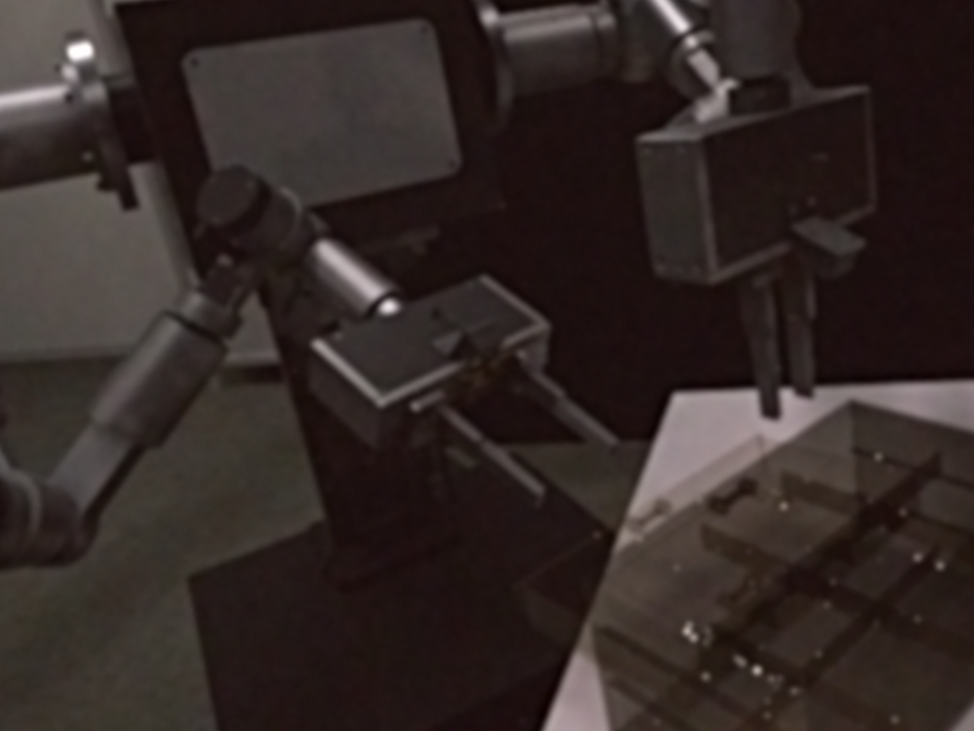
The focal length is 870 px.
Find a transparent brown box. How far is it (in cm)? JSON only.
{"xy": [942, 555], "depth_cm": 40.3}
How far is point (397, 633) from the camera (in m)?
1.003
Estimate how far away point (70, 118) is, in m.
0.714
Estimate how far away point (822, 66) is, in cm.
141.0
